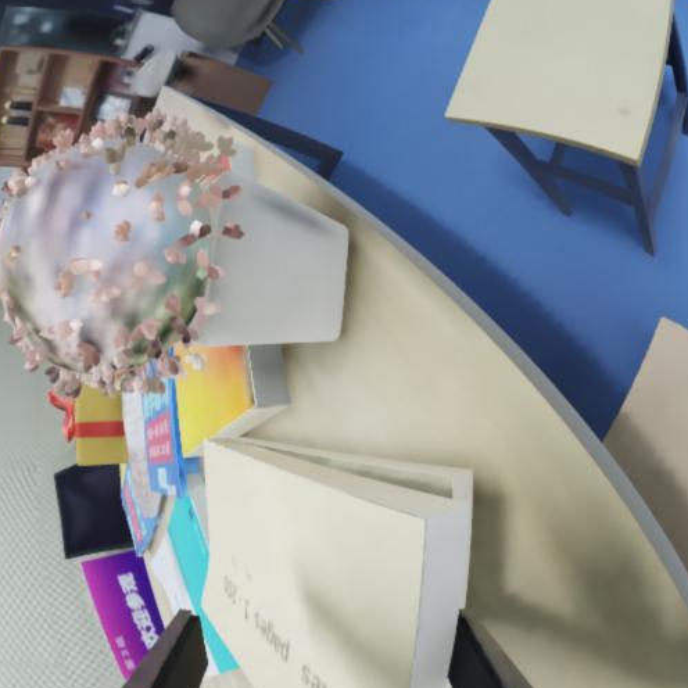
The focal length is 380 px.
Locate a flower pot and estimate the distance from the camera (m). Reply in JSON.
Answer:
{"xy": [189, 255], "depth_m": 0.115}

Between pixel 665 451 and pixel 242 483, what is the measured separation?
37.3cm

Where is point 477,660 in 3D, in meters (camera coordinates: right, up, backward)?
(0.037, -0.081, -0.069)

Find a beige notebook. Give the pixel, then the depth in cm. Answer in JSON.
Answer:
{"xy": [354, 555], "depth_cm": 10.1}

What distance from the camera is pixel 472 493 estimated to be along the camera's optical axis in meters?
0.125

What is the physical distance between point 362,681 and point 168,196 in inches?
6.86

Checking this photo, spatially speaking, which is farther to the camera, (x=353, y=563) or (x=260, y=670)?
(x=260, y=670)

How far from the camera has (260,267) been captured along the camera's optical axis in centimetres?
15.0

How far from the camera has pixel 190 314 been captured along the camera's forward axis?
129 mm

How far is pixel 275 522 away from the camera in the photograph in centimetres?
14.5

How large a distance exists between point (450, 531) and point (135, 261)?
0.117 metres

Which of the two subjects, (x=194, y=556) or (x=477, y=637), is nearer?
(x=477, y=637)

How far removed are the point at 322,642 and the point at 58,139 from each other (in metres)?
0.215

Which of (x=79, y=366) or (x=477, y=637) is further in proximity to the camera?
(x=79, y=366)

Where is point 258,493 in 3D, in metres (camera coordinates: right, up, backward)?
(-0.039, -0.068, -0.160)

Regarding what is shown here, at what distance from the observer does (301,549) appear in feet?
0.414

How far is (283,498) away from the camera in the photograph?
139 mm

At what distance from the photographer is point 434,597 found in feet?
0.268

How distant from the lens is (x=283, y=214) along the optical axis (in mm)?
157
